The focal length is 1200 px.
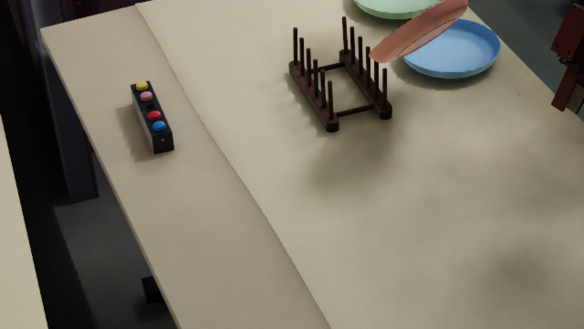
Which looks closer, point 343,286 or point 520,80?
point 343,286

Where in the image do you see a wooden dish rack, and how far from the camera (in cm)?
[317,96], 215.0 cm

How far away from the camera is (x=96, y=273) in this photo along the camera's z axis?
2996 mm

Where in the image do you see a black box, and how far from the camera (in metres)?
[150, 120], 2.085 metres

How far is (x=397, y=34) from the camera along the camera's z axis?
192.4 cm

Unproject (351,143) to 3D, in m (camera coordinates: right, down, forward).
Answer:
(0.103, -0.036, 2.072)

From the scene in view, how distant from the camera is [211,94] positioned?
220.9cm

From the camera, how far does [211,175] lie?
2.020 metres

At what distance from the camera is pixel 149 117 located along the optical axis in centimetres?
208.5

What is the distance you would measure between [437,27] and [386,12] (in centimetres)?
41.9

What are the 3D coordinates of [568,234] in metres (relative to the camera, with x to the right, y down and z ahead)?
(0.430, 0.109, 1.864)

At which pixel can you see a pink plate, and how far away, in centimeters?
[431, 29], 194.1 centimeters

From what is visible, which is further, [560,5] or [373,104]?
[560,5]

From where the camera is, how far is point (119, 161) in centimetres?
206.3

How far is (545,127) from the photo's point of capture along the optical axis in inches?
82.11

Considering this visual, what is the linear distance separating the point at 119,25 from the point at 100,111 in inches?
11.78

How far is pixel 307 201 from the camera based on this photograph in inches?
76.93

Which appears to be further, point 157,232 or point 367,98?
point 367,98

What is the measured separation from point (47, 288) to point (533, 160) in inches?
55.87

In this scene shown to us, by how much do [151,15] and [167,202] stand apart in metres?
0.602
